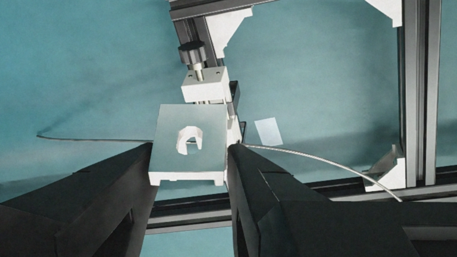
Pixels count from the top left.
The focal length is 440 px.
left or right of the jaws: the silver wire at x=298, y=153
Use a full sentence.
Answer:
Compared with the jaws, the silver wire at x=298, y=153 is off to the right.
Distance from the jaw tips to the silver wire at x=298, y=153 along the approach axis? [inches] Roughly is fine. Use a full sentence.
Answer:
Along where the gripper points, the separation between its tips and the silver wire at x=298, y=153 is 6 inches.
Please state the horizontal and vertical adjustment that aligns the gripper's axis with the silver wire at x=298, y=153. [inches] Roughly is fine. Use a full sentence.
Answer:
The alignment correction needed for the silver wire at x=298, y=153 in the end effector's frame is 2 inches right and 2 inches down.
